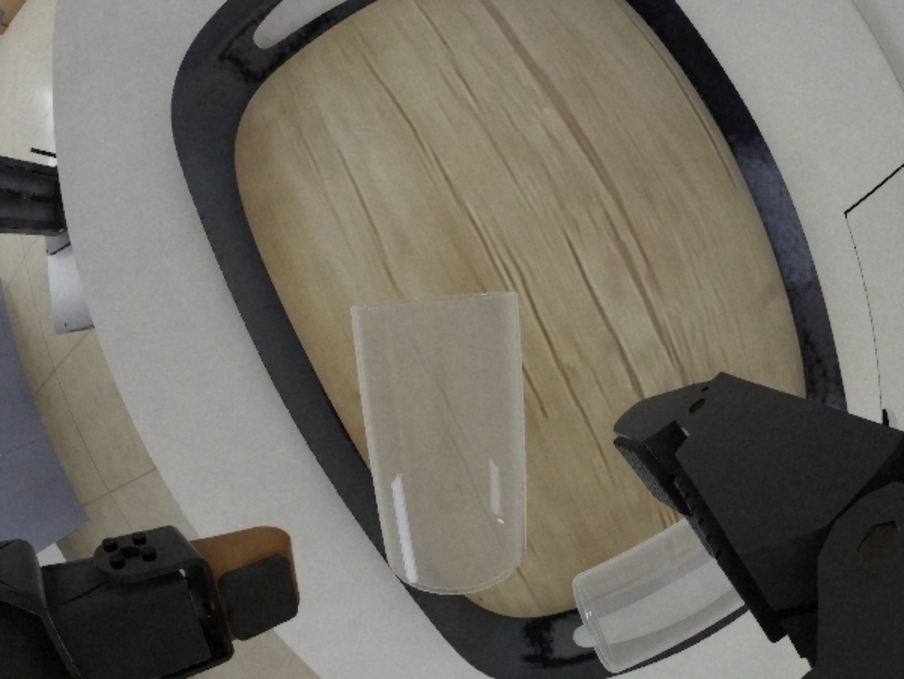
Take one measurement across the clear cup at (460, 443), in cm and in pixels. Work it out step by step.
Physical size: about 5.9 cm
Endpoints: (368, 453), (524, 437)
Size in the image = sqrt((524 - 368)^2 + (453 - 437)^2) = 157 px
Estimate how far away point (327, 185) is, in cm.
19.1
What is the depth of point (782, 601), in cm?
2.3
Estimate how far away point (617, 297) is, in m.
0.183
